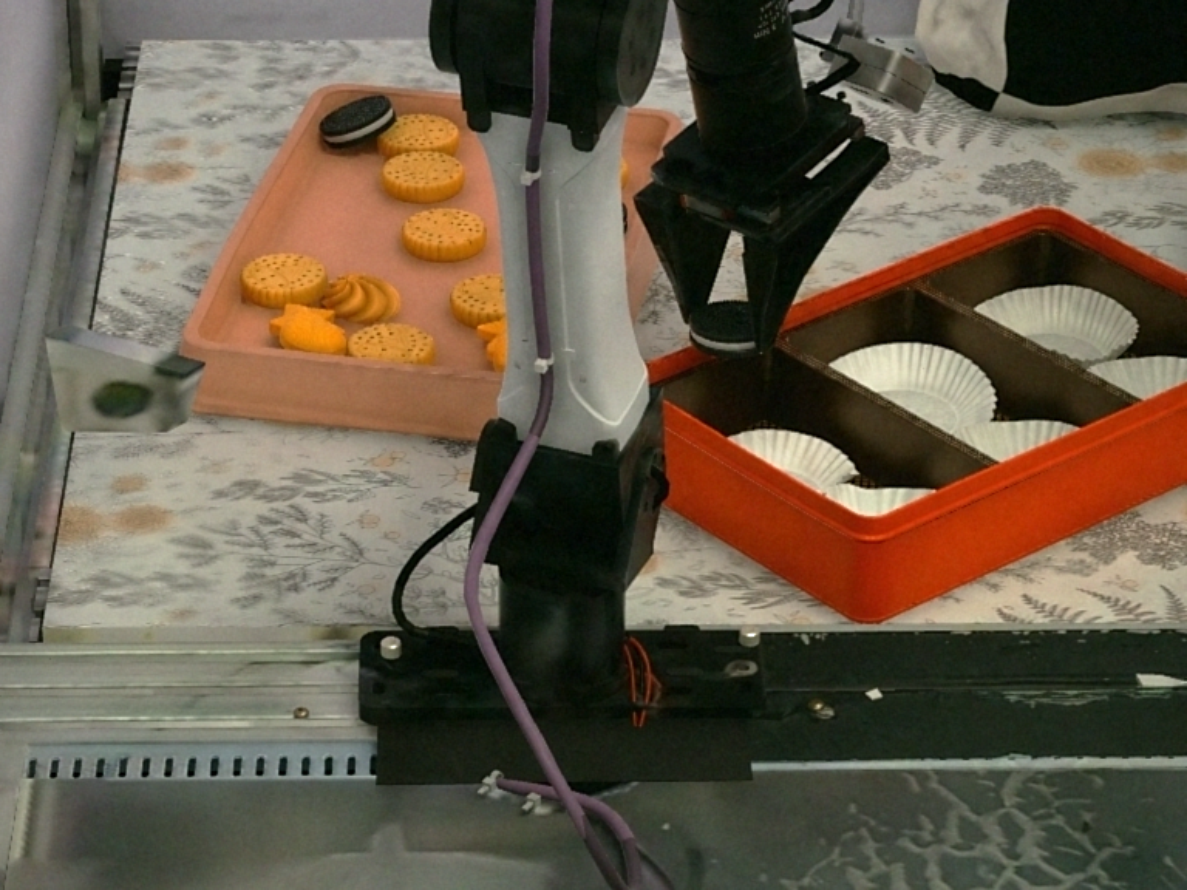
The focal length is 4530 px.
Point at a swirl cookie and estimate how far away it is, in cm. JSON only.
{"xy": [351, 306], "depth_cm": 253.3}
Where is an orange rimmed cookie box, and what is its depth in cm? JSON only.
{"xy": [1102, 479], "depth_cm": 237.5}
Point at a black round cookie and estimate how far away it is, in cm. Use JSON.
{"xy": [354, 121], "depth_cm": 271.4}
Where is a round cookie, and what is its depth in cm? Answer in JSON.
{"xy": [461, 243], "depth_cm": 259.7}
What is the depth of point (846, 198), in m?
2.366
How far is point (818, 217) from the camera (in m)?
2.370
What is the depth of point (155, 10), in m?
2.931
